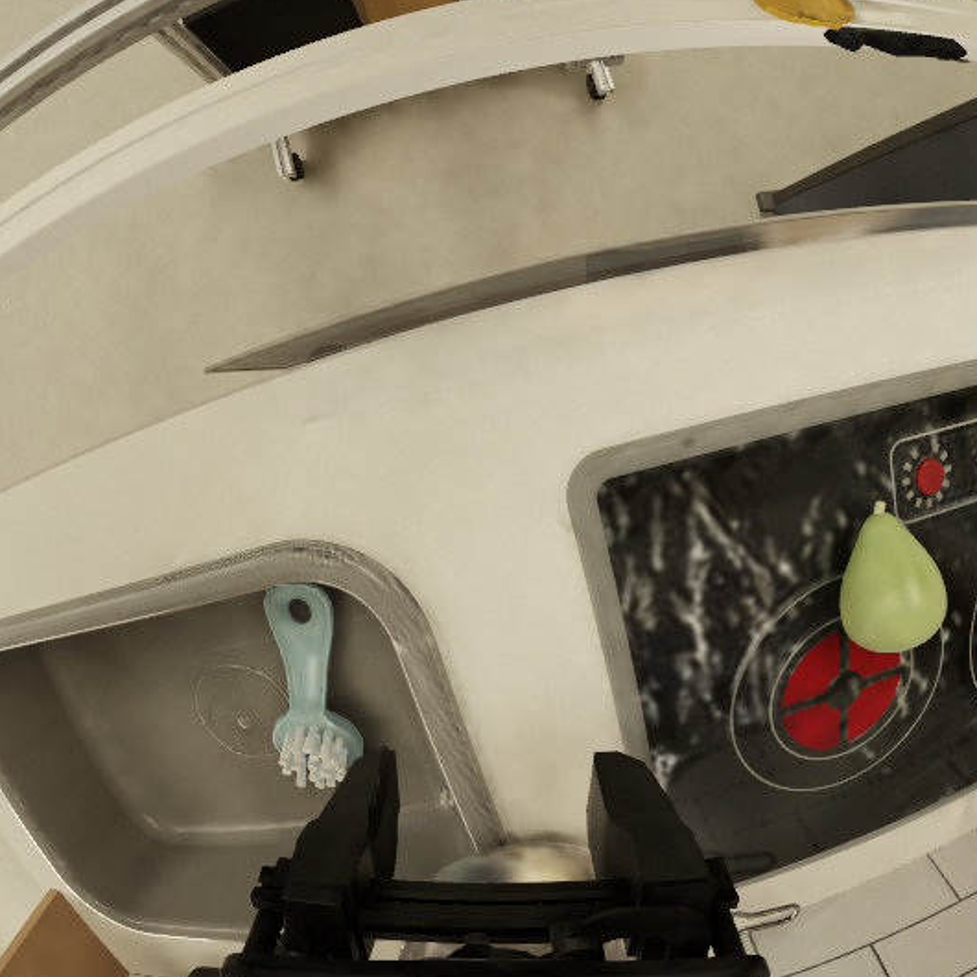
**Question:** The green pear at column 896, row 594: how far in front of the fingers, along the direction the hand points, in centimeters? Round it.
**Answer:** Looks like 1 centimeter.

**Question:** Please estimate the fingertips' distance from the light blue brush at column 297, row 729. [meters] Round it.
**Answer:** That's about 0.14 meters.

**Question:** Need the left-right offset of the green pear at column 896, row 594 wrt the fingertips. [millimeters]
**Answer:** 113 millimeters right, more or less.

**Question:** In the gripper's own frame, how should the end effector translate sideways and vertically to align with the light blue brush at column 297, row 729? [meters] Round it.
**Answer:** Move the gripper 0.09 meters left and 0.05 meters down.

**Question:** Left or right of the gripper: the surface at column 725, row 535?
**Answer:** Right, I think.

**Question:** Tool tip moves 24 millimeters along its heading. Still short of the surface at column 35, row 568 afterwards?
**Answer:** Yes

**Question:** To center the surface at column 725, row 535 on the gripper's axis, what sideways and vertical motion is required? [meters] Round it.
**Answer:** The sideways and vertical offset from the gripper's axis to the surface at column 725, row 535 is 0.07 meters right and 0.05 meters up.

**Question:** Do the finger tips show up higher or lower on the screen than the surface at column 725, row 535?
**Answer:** The finger tips are lower in the photo.

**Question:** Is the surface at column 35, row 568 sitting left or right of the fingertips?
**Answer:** Should be left.

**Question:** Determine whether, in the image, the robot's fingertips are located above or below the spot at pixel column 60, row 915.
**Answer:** In the image, the robot's fingertips are above the spot at pixel column 60, row 915.

